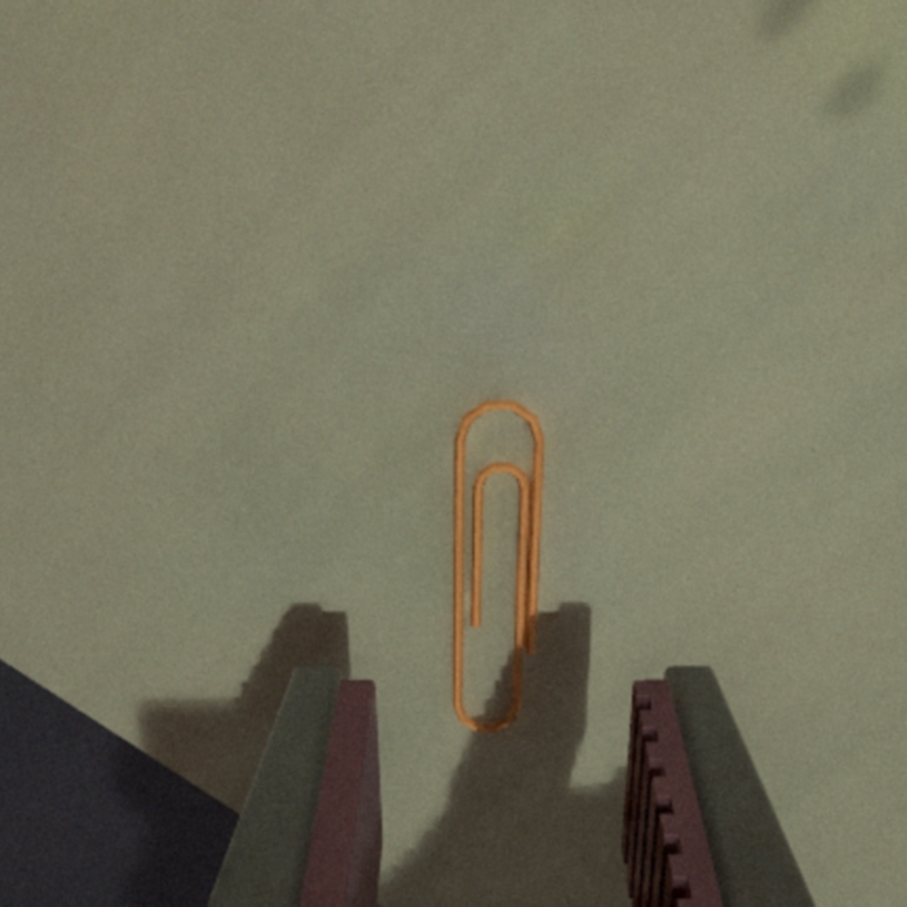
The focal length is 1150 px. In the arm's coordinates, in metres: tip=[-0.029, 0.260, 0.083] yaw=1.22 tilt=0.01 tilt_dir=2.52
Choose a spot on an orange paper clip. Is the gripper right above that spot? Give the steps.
Orange paper clip: pixel (475, 492)
Going straight down, the gripper lands at: (496, 545)
Offset right in the image ≈ -0.002 m
Offset up in the image ≈ 0.009 m
Image right, in the arm's axes = (cos(yaw), sin(yaw)) = (cos(1.22), sin(1.22)) = (0.344, 0.939)
Image up, in the arm's axes = (-sin(yaw), cos(yaw)) = (-0.939, 0.344)
Move = offset right · image right + offset up · image up = -0.002 · (0.344, 0.939) + 0.009 · (-0.939, 0.344) = (-0.009, 0.001) m
Goal = tip + move = (-0.029, 0.260) + (-0.009, 0.001) = (-0.038, 0.261) m
Distance to move = √((-0.009)² + 0.001²) = 0.009 m
Lined up (within 0.02 m)? 0.009 < 0.02, so yes
